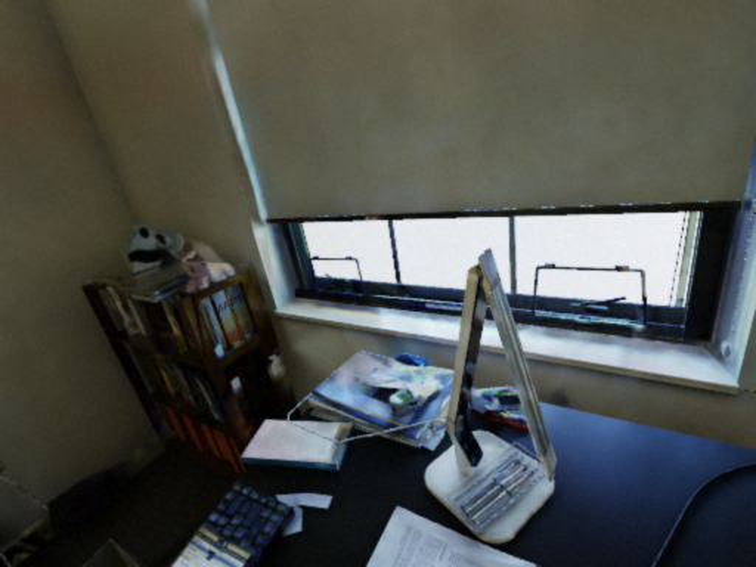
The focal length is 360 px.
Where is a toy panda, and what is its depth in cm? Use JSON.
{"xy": [135, 241], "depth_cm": 128.5}
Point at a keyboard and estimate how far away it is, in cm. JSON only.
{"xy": [259, 532], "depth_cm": 58.4}
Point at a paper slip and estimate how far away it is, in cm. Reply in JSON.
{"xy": [325, 499], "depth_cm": 65.1}
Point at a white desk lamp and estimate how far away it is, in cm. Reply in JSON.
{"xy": [513, 526], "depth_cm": 54.9}
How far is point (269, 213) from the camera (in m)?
1.29
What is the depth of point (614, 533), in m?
0.53
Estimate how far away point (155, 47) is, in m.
1.16
